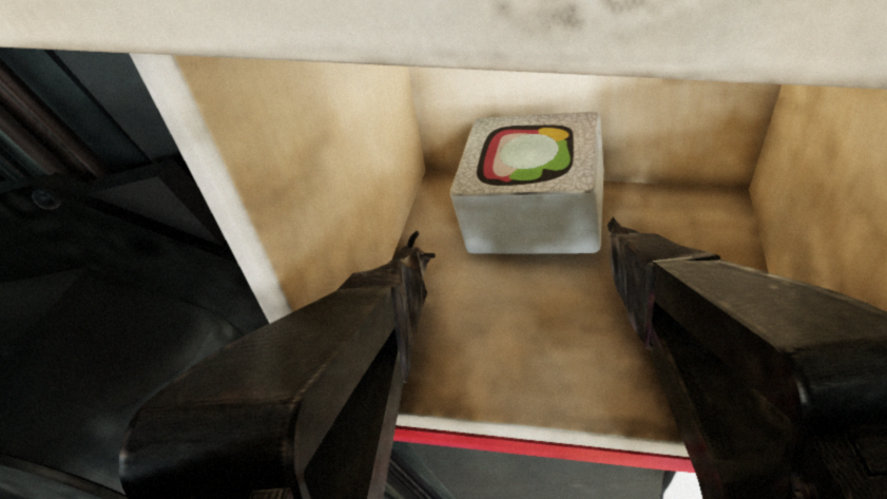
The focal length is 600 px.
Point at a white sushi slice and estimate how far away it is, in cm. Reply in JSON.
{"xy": [504, 171], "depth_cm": 15.6}
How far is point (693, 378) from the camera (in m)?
0.117
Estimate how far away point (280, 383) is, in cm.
7.8
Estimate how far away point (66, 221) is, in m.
0.217
